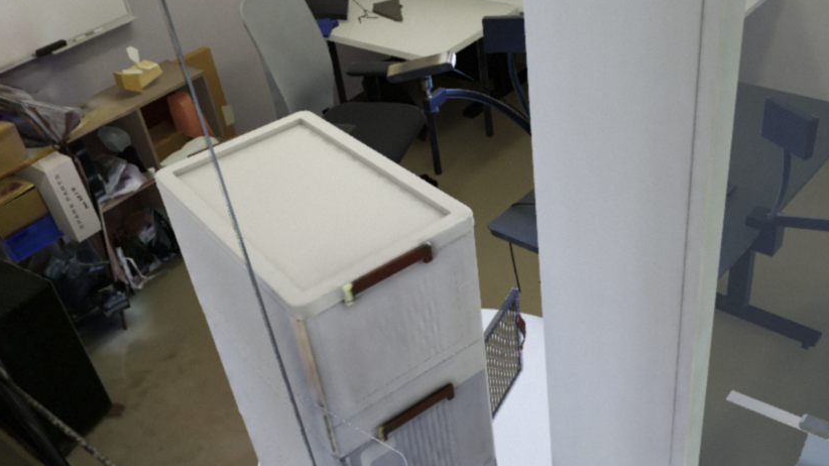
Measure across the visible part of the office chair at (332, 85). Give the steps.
Physical span ≈ 83.2 cm
Endpoints: (240, 15), (410, 145)
Span in the image = √((410 − 240)² + (145 − 15)²) = 214 px
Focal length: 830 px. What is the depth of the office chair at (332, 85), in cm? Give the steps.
Depth = focal length × physical span ÷ span in the image = 830 × 83.2 ÷ 214 = 322.7 cm
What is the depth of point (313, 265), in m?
1.103
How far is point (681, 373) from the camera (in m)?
0.793
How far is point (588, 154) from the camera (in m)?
0.719
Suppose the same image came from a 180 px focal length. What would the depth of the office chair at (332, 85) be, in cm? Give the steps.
Depth = focal length × physical span ÷ span in the image = 180 × 83.2 ÷ 214 = 70.0 cm
